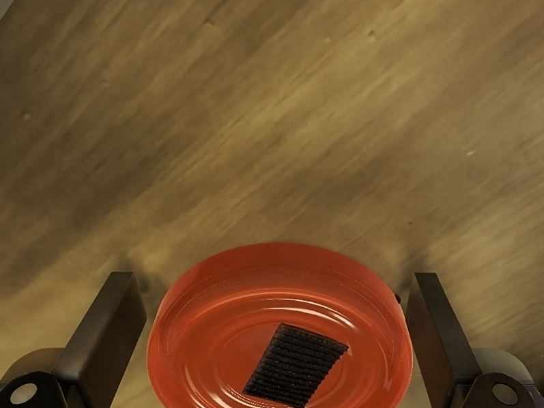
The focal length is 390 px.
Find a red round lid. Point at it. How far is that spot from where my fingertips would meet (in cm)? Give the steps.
Where the fingertips would meet: at (276, 270), depth ≈ 13.6 cm
Red round lid: at (264, 348), depth ≈ 13.1 cm
Ahead = object depth - fingertip depth = 13.1 - 13.6 = -0.5 cm
Right of the fingertips ≈ -0.4 cm
Down from the fingertips ≈ 2.6 cm
Straight-line distance = √(ahead² + right² + down²) = √((-0.5)² + (-0.4)² + 2.6²) = 2.7 cm
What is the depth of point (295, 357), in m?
0.132
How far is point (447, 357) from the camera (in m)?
0.092
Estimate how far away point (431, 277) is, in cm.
11.6
